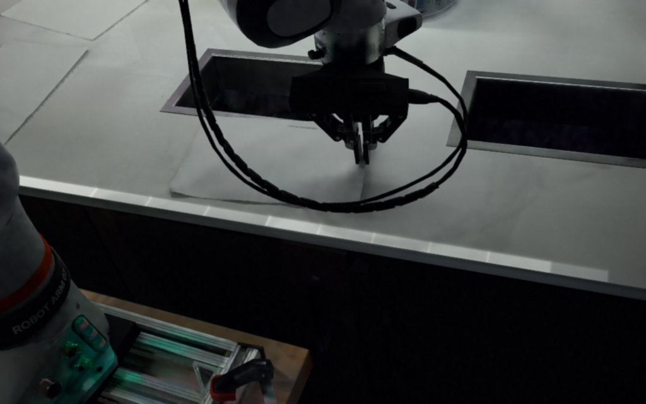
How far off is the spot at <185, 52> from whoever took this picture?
Approx. 47.0 in.
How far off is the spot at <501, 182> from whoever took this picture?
Approx. 34.2 in.
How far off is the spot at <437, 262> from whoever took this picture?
Approx. 32.2 in.
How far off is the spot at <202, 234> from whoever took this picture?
Approx. 36.9 in.
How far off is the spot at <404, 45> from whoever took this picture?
Approx. 44.3 in.
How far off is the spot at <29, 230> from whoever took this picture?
Approx. 26.9 in.
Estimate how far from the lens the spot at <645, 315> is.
Approx. 30.4 in.
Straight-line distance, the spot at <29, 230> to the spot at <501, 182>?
Approx. 22.8 in.
